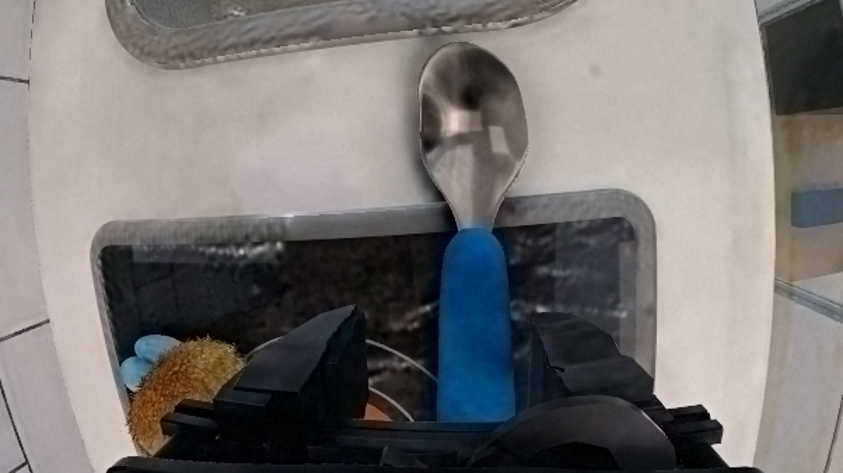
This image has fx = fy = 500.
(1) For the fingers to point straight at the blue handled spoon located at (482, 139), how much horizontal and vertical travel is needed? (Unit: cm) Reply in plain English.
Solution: I'd say 1.0 centimetres to the right and 5.6 centimetres up.
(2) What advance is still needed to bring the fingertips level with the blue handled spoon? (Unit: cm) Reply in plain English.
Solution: Roughly 2.3 centimetres ahead of the tips.
